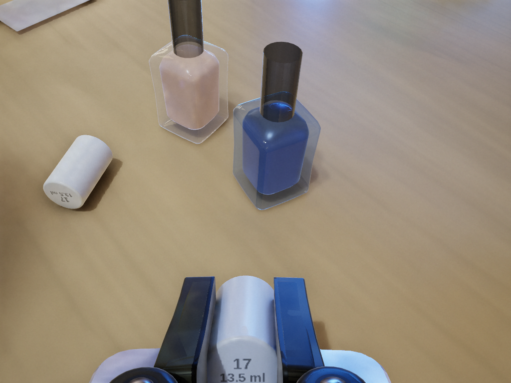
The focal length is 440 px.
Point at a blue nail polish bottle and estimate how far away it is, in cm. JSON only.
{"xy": [286, 131], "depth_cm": 16.1}
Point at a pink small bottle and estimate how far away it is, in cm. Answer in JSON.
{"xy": [175, 66], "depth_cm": 18.5}
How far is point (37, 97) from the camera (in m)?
0.230
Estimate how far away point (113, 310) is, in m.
0.156
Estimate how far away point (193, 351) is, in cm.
8.0
